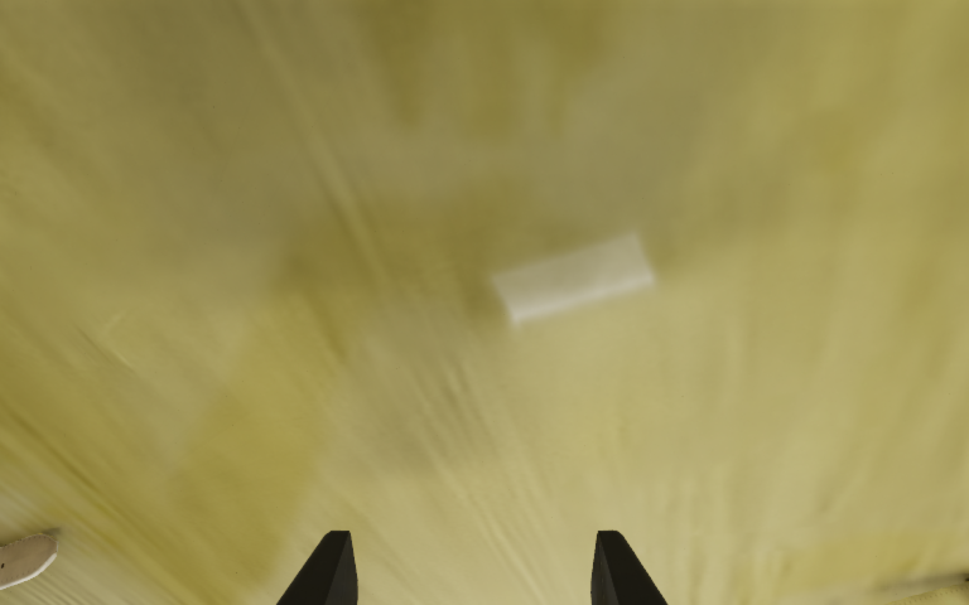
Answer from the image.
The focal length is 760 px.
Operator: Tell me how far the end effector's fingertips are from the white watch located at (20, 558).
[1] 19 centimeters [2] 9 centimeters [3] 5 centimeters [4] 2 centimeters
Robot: 1
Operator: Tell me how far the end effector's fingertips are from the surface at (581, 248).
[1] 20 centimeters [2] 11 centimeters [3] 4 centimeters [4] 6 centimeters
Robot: 4
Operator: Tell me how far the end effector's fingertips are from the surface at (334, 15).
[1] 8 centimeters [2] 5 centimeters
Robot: 1
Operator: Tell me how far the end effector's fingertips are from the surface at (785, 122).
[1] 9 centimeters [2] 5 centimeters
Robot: 1
